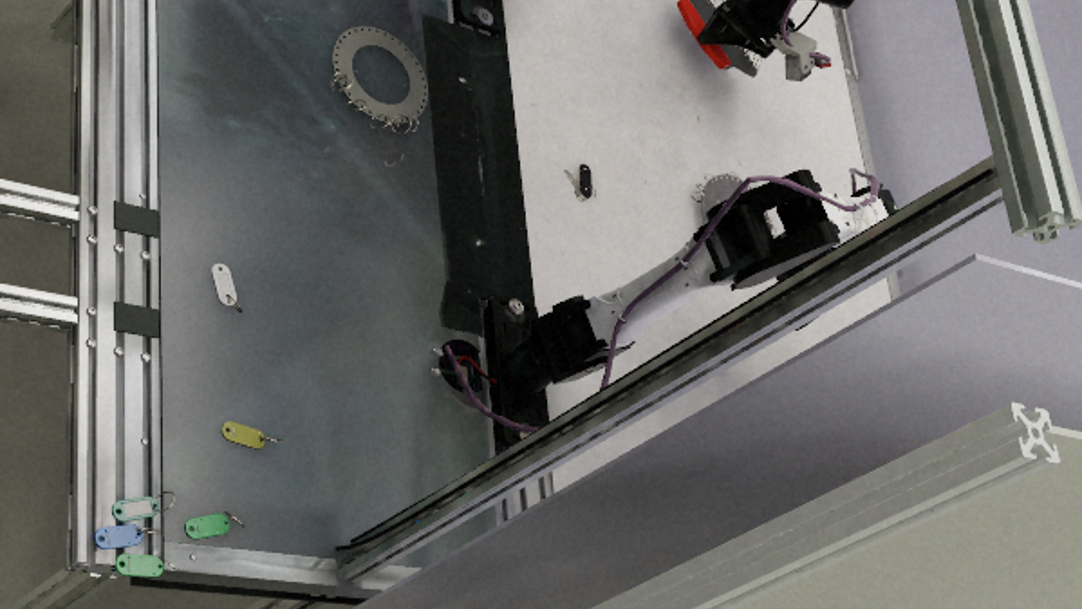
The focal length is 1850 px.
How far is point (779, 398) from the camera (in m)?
1.562
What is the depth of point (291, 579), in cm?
194.3
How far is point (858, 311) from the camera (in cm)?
278.7
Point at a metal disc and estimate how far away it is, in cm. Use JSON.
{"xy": [416, 76], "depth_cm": 237.6}
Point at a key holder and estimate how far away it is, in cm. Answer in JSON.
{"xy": [690, 4], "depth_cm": 273.4}
